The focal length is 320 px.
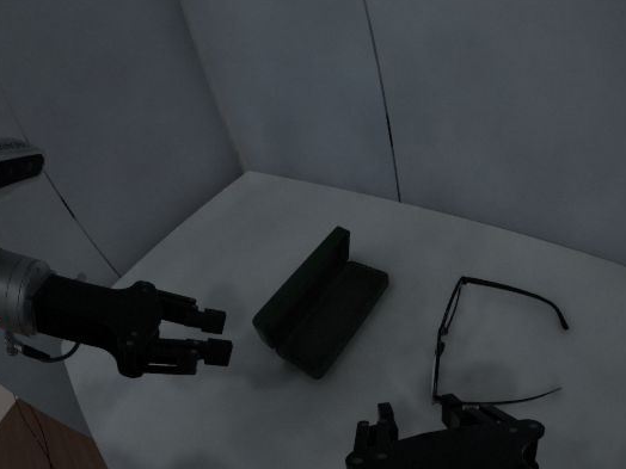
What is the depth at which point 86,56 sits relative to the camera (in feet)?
1.37

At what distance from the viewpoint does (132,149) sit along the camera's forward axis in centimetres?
55.5

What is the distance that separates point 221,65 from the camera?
58.4cm

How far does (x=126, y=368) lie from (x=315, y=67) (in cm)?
46.0

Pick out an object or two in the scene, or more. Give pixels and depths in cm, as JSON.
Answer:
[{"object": "black glasses", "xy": [439, 344], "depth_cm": 26.4}, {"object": "green glasses case", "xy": [324, 322], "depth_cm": 37.9}]

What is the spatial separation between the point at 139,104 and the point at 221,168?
26.6 cm

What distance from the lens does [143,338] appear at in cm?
17.3

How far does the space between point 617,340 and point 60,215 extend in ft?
2.86

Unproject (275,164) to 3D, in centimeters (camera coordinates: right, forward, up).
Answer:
(-8.5, 69.5, 15.7)

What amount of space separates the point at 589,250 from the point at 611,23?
301 millimetres

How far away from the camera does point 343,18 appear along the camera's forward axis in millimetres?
358

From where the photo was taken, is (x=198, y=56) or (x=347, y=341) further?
(x=198, y=56)

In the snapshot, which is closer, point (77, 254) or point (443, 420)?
point (443, 420)

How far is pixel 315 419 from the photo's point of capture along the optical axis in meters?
0.29

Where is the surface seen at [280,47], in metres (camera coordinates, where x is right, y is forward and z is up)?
(-0.059, 0.460, 0.309)

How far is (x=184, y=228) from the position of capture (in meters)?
0.65

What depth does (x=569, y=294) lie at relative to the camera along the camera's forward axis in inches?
11.71

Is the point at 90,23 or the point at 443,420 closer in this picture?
the point at 443,420
